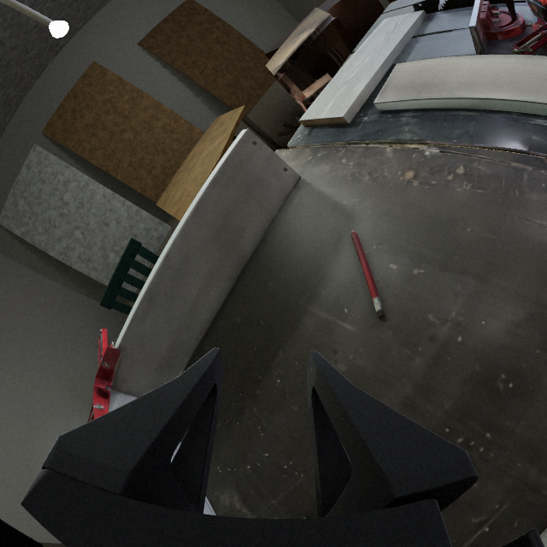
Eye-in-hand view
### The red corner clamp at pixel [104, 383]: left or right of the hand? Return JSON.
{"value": "left"}

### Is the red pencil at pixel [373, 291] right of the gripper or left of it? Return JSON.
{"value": "right"}

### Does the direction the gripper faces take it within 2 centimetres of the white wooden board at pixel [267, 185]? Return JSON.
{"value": false}

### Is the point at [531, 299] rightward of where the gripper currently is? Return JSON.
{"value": true}

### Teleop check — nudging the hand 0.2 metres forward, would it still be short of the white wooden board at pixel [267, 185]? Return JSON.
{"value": true}

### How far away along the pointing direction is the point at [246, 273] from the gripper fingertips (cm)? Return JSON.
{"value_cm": 31.6}

